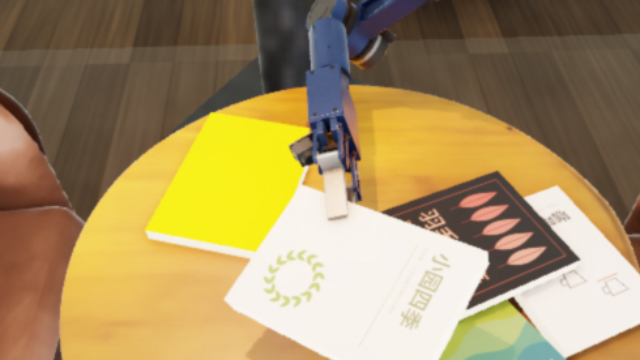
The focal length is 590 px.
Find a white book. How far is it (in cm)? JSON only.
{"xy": [379, 269], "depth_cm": 56.1}
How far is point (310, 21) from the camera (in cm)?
79.6
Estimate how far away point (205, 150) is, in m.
0.821
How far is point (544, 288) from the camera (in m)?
0.692
